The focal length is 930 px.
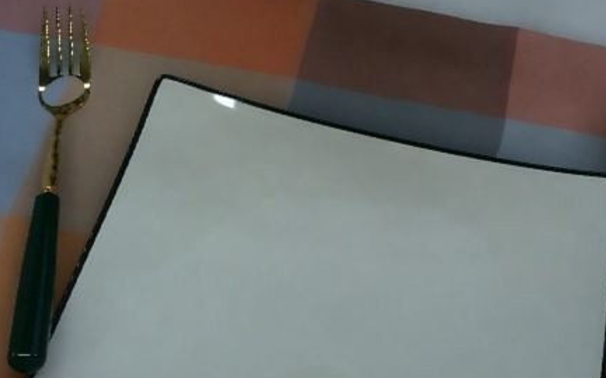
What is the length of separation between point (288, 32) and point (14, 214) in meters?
0.161

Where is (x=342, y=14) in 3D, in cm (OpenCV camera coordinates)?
(2.1, -9.0, 48.0)

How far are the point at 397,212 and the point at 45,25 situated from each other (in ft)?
0.638

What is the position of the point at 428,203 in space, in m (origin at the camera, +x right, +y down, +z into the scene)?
(0.056, 0.007, 0.407)

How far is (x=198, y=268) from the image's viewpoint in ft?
1.284

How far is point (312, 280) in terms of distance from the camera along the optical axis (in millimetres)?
389

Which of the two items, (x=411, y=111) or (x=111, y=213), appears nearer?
(x=111, y=213)

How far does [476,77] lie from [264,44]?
4.25 inches

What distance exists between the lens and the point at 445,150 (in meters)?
0.417

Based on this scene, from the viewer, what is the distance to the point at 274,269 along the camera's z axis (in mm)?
392

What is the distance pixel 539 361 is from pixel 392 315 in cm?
6.2

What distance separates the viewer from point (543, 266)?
0.387 metres

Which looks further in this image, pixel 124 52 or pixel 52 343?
pixel 124 52

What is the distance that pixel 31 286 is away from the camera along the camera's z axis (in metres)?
0.370

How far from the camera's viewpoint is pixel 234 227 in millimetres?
402

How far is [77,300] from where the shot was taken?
0.377m

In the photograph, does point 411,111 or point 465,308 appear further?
point 411,111
